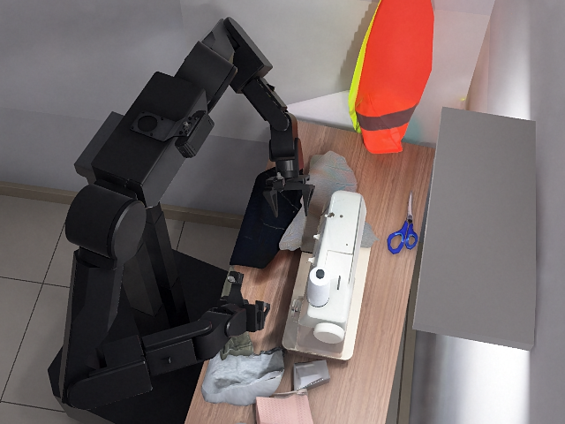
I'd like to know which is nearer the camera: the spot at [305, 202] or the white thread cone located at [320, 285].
The white thread cone located at [320, 285]

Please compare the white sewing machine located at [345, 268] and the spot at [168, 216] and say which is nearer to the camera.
The white sewing machine located at [345, 268]

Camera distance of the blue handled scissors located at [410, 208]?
7.4 ft

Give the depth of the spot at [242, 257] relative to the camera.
7.1 ft

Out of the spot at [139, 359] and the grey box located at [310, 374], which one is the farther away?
The grey box located at [310, 374]

